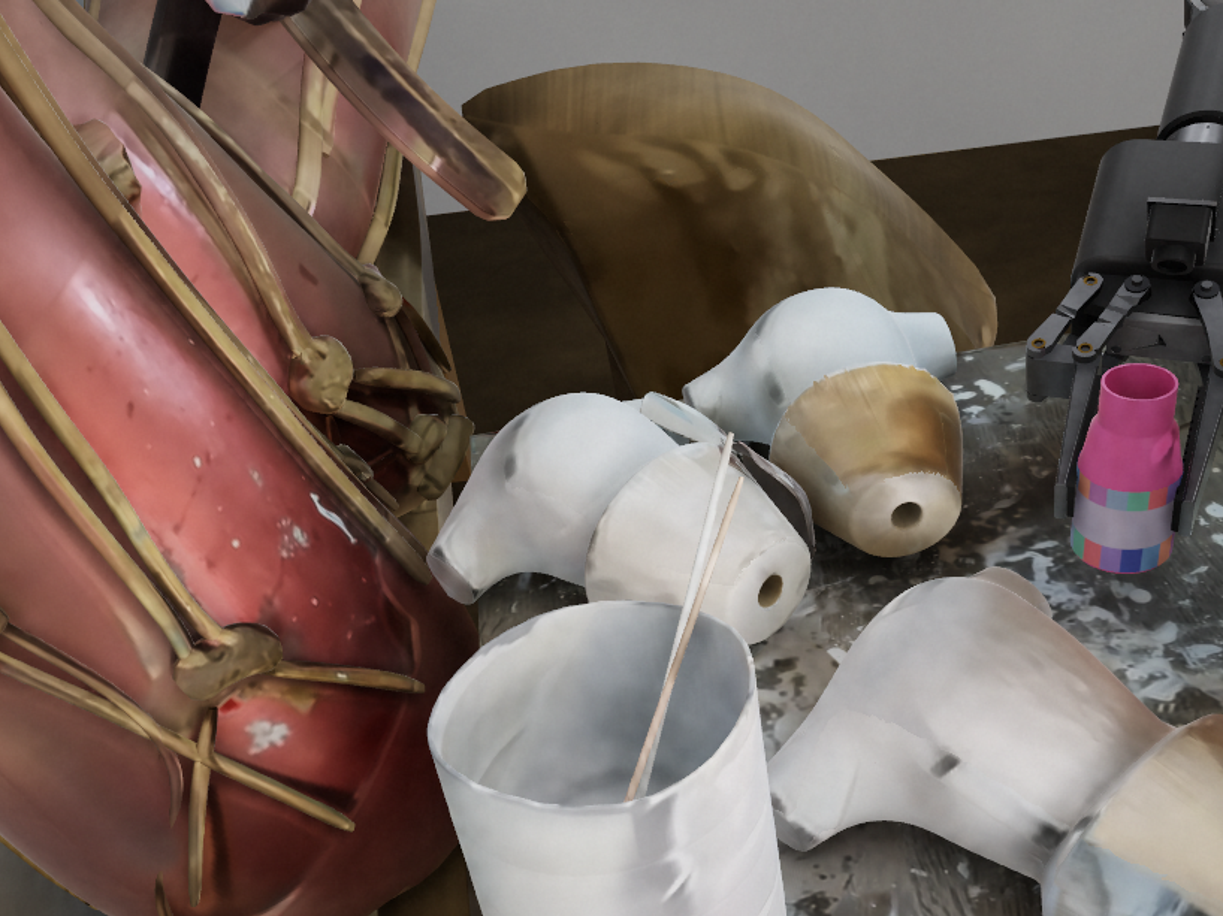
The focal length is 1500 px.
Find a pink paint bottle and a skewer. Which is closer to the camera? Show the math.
Pink paint bottle: at (1108, 529), depth ≈ 59.5 cm
Skewer: at (718, 487), depth ≈ 46.2 cm
Depths: 46.2 < 59.5
Closer: skewer
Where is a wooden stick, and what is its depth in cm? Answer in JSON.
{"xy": [636, 782], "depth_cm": 46.0}
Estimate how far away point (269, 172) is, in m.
1.106
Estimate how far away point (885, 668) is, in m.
0.522
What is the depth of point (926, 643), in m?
0.517
